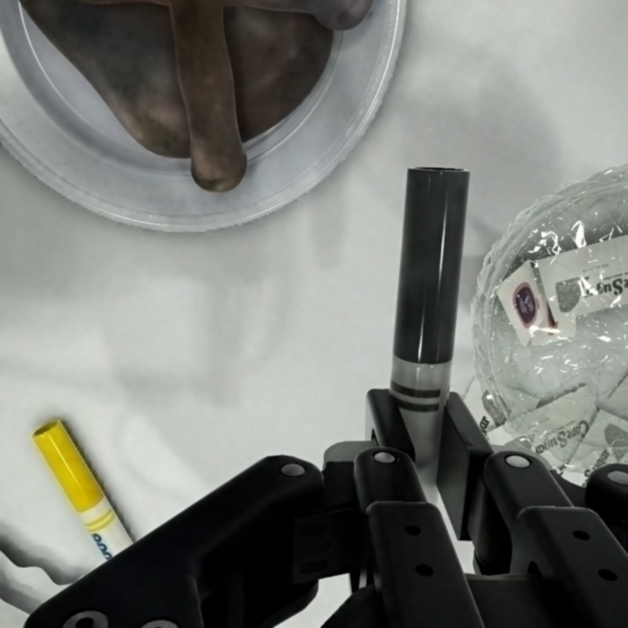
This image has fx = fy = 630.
The 3D distance between the surface at (x=289, y=275) and the surface at (x=3, y=269) comes to 13 centimeters.
The marker at (x=115, y=537) is at a depth of 32 centimeters.
The camera is separated from the surface at (x=228, y=563) by 10 centimeters.
In this image, the depth of the surface at (x=356, y=231) is roughly 29 centimeters.
The range offset of the surface at (x=331, y=7) beyond the surface at (x=625, y=609) is 15 centimeters.
The scene depth at the surface at (x=3, y=269) is 29 centimeters.
In this image, the depth of the surface at (x=289, y=275) is roughly 30 centimeters.
From the viewpoint of this photo, the surface at (x=409, y=76) is 27 centimeters away.
